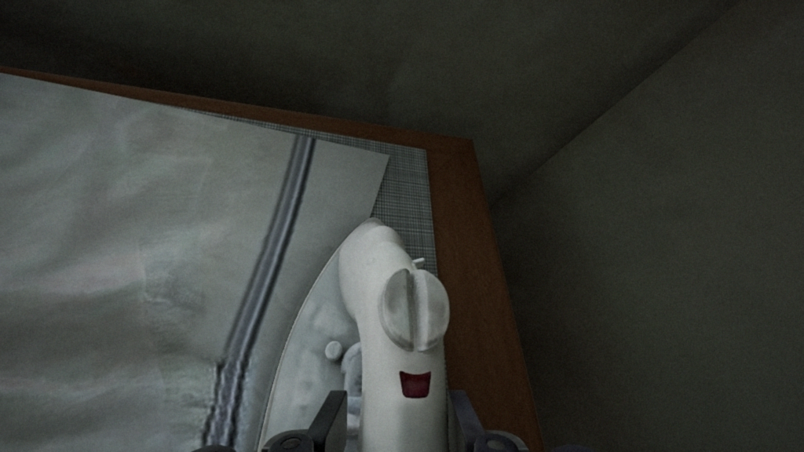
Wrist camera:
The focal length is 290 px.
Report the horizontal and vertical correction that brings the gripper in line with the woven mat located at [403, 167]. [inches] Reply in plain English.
Translate 0.2 inches right and 6.5 inches up.

